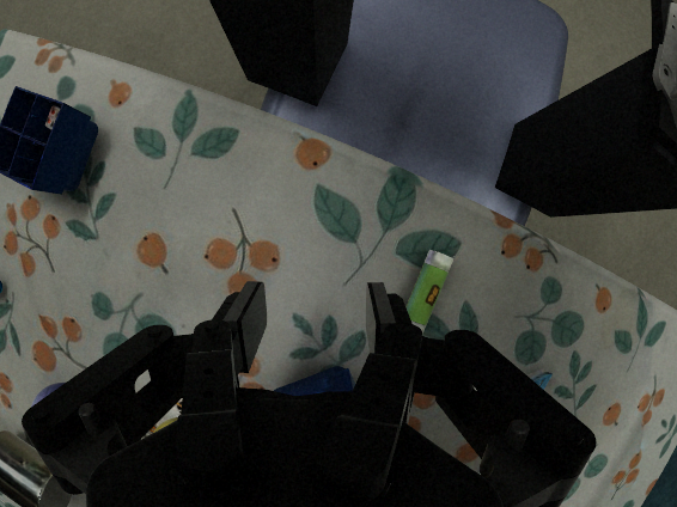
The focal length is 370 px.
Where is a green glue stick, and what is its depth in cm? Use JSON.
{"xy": [434, 264], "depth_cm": 23.5}
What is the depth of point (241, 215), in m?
0.246
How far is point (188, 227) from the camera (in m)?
0.244
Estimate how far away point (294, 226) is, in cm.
24.8
